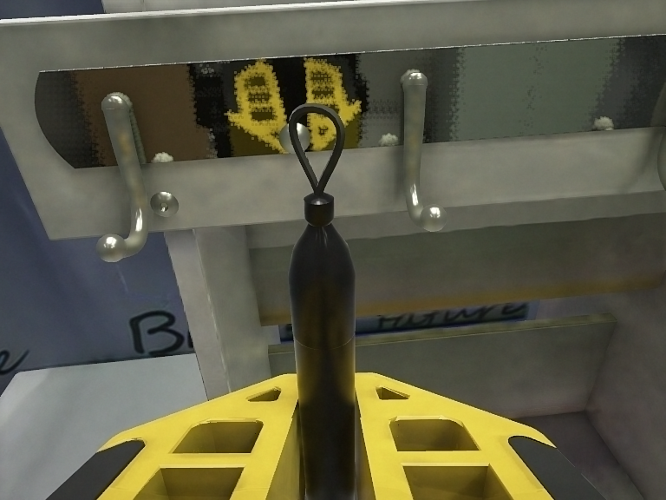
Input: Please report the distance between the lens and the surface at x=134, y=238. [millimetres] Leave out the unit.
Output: 124
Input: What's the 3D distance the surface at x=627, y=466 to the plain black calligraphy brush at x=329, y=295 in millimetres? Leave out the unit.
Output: 464
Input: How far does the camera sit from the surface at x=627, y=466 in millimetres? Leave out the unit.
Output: 400
